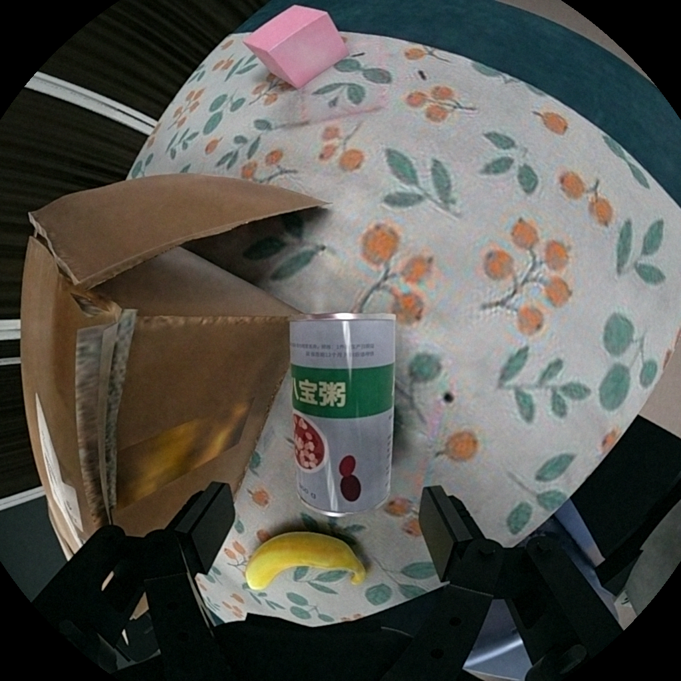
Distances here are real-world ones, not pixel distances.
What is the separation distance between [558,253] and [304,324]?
0.568ft

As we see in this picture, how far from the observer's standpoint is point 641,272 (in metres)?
0.114

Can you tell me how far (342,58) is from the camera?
181mm

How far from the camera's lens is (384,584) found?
0.200 metres

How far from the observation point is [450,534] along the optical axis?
0.068m

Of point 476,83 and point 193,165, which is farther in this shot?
point 193,165

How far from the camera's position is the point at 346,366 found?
0.137 meters

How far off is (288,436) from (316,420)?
0.095 metres

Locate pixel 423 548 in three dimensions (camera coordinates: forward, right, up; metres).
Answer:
(0.186, 0.071, -0.179)

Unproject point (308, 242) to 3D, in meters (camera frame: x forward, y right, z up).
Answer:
(0.206, -0.025, 0.076)

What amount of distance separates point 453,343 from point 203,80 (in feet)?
1.609

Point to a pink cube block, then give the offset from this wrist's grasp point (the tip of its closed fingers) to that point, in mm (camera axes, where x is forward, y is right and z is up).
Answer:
(300, 50), offset (50, -30, 336)

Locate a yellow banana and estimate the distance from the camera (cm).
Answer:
[284, 556], 19.8 cm

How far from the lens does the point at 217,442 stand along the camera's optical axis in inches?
6.73

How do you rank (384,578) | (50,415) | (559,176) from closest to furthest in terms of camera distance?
(50,415) → (559,176) → (384,578)

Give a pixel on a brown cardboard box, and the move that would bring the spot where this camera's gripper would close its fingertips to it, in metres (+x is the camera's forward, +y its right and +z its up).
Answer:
(110, 308), offset (-0.036, -0.070, 0.079)

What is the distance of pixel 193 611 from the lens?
0.108 feet

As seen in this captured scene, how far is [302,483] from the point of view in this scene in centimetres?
15.4

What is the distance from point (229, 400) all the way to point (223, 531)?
8.9 centimetres

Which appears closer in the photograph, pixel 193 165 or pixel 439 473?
pixel 439 473
